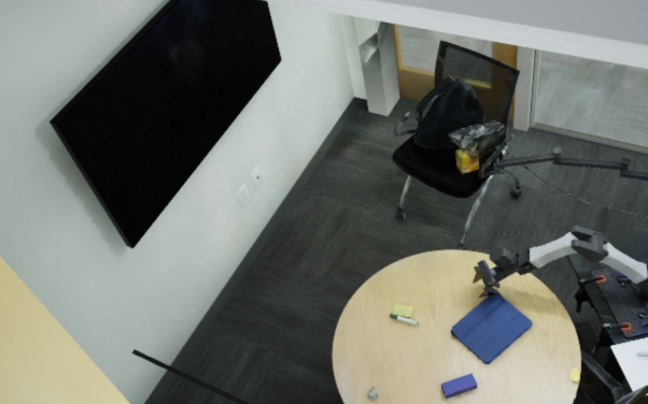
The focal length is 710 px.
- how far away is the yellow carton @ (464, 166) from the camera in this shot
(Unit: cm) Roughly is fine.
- Approximately 355 centimeters.
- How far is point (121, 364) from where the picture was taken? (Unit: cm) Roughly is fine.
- It's 323 centimeters away.
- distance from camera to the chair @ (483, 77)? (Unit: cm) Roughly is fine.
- Looks like 351 centimeters.
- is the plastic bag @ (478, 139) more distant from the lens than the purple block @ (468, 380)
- Yes.
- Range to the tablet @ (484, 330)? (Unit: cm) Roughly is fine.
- The depth is 274 centimeters.
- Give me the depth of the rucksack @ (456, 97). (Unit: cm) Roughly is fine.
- Depth: 353 centimeters.
